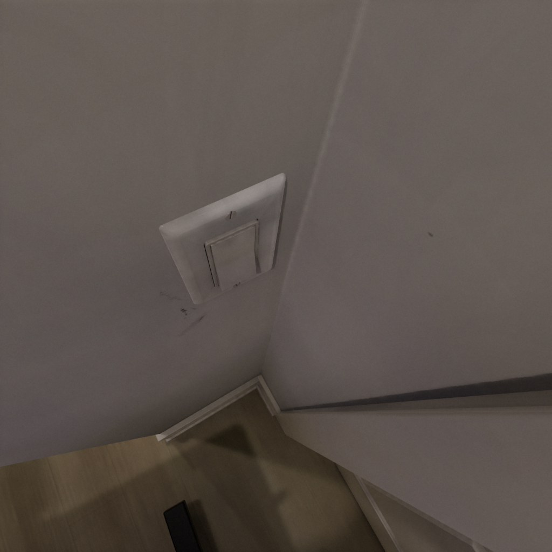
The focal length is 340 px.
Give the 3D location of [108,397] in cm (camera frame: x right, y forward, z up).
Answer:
(-18.8, 38.2, -13.6)

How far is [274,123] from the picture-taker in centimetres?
14.2

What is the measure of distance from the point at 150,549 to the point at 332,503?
608 mm

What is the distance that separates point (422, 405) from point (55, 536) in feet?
4.594

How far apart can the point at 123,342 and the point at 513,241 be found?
0.256 m

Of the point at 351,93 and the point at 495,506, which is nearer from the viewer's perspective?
the point at 351,93

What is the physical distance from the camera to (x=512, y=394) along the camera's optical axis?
137 millimetres

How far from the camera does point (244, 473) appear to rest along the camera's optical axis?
118.6cm

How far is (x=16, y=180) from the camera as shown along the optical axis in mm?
103

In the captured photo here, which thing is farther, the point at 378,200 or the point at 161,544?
the point at 161,544

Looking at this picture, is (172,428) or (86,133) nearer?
(86,133)

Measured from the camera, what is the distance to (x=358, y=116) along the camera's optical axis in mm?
142

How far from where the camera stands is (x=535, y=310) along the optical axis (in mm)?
111

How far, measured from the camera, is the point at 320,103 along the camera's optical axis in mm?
147

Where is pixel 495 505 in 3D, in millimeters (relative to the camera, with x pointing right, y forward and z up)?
(104, 162, -109)

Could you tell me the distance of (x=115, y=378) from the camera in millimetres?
335

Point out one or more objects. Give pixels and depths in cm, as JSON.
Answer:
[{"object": "light switch rocker", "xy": [234, 264], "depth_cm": 22.4}]

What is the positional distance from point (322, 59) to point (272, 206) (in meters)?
0.079
